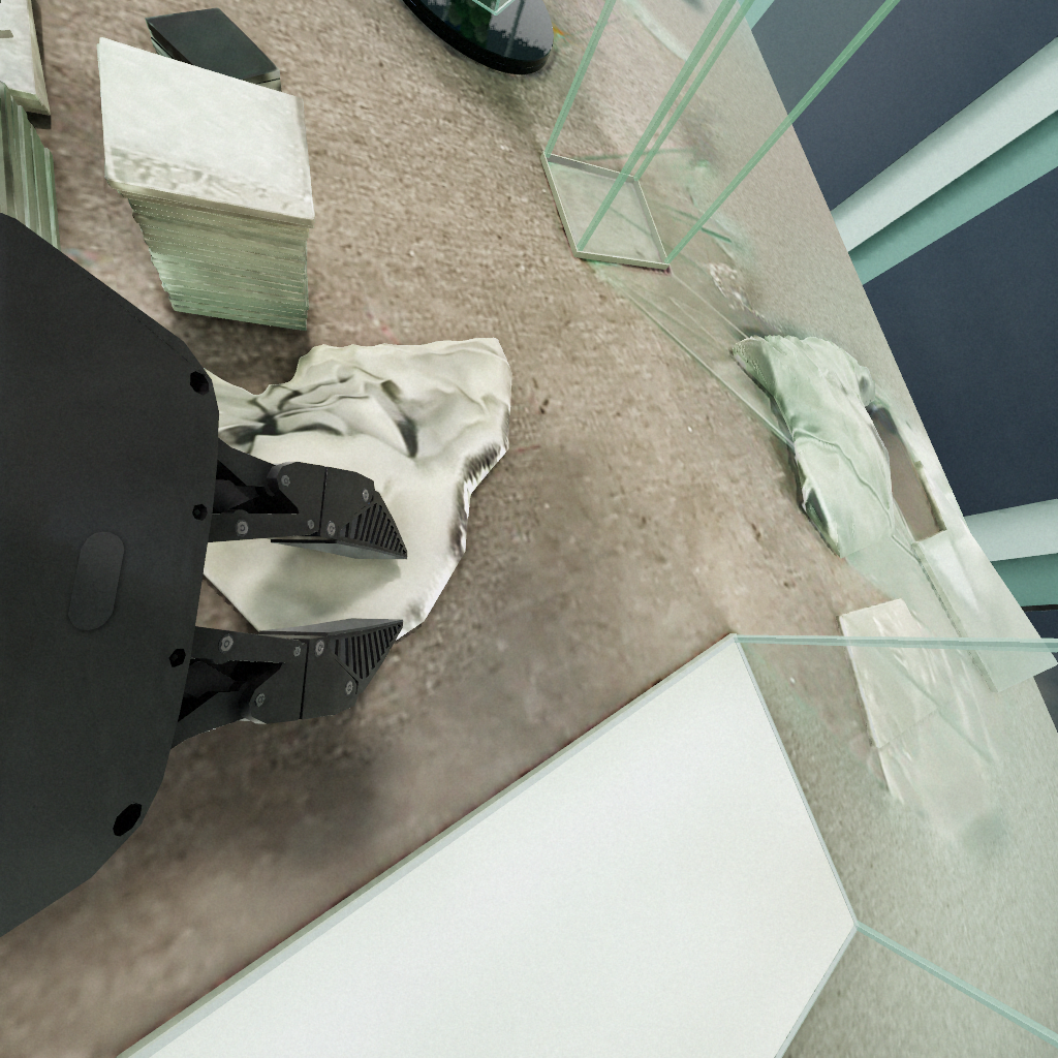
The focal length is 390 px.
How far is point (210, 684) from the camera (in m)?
0.095
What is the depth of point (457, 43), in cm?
37.0
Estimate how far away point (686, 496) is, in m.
0.364
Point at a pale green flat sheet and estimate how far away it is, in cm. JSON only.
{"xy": [975, 616], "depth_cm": 52.3}
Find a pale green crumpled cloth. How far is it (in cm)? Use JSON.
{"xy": [821, 435], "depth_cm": 43.6}
